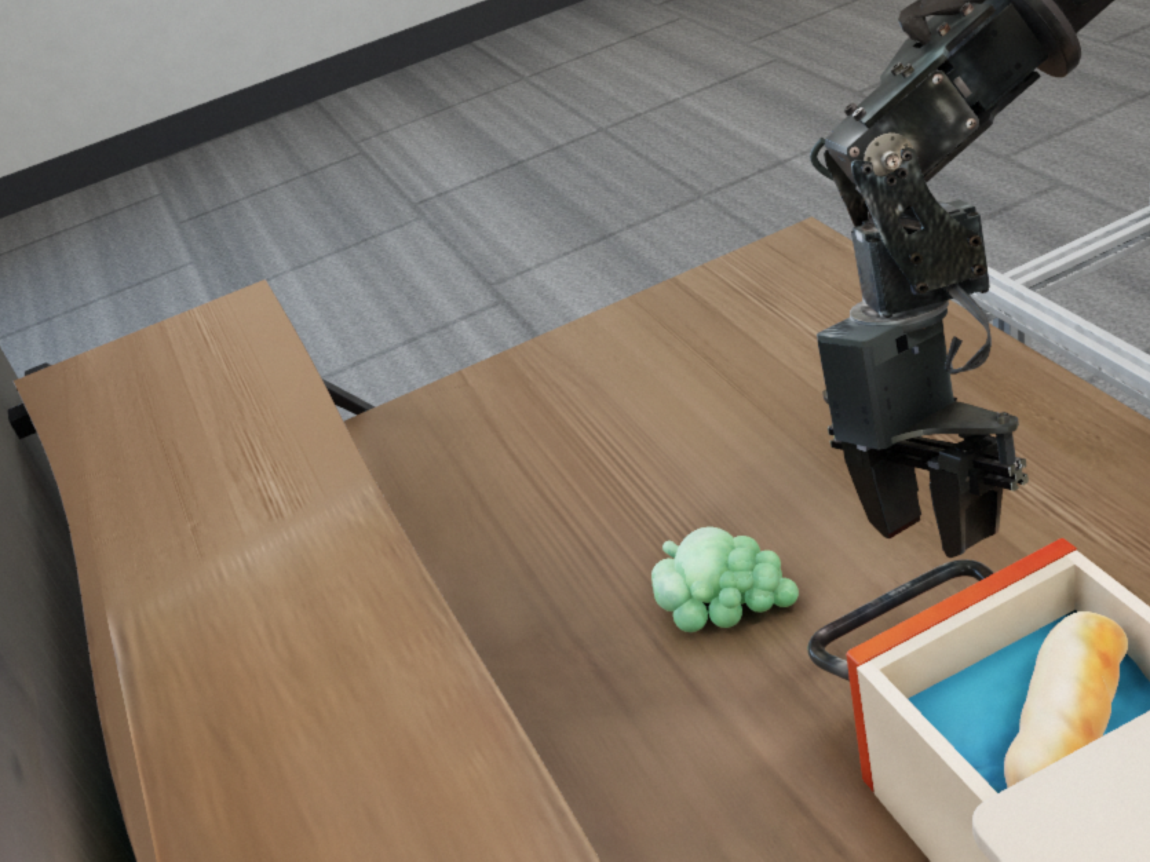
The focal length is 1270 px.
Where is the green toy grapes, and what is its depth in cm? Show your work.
Pixel: (685, 583)
Endpoints: (655, 598), (778, 555)
Apparent span = √((778 − 655)² + (598 − 555)²) = 130 px
Actual span ≈ 7.0 cm
Distance = focal length × actual span / apparent span = 1270 × 7.0 / 130 = 68.4 cm
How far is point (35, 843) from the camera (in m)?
0.487
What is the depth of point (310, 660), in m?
0.551
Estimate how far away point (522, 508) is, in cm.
81.0
